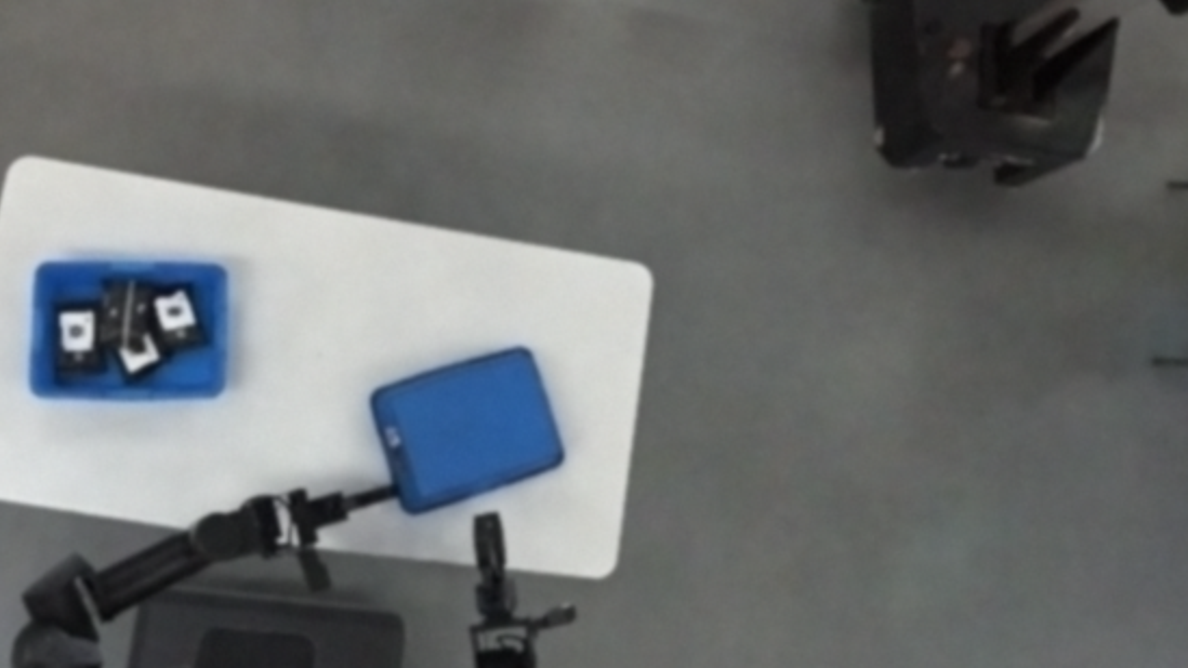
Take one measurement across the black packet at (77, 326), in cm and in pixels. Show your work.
Physical size ≈ 13.1 cm
Opposite edges: (75, 300), (81, 375)
Apparent size = √((81 - 75)² + (375 - 300)²) = 75 px
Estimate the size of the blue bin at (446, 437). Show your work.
Physical size ≈ 30.9 cm
Opposite edges: (385, 455), (549, 401)
Apparent size = √((549 - 385)² + (455 - 401)²) = 173 px
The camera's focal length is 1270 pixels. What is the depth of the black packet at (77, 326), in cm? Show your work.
Distance = focal length · physical size / apparent size = 1270 · 13.1 / 75 = 221.8 cm
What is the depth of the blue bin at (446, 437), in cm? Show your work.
Distance = focal length · physical size / apparent size = 1270 · 30.9 / 173 = 226.8 cm
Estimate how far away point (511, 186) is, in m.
3.25
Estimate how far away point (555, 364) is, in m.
2.41
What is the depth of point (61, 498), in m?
2.20
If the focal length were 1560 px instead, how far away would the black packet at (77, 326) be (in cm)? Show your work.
Distance = focal length · physical size / apparent size = 1560 · 13.1 / 75 = 272.5 cm
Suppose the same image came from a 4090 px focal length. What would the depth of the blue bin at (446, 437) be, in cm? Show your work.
Distance = focal length · physical size / apparent size = 4090 · 30.9 / 173 = 730.5 cm
